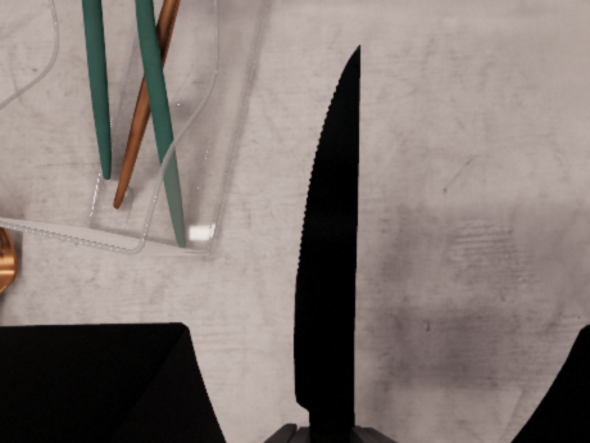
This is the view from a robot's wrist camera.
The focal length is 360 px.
Input: Measure the gap from the fingertips to the copper fork.
Output: 0.204 meters
Input: Measure the gap from the fingertips to the copper spoon at [139, 121].
Output: 0.157 meters
Input: Measure the gap from the fingertips to the teal spoon at [150, 48].
Output: 0.165 meters
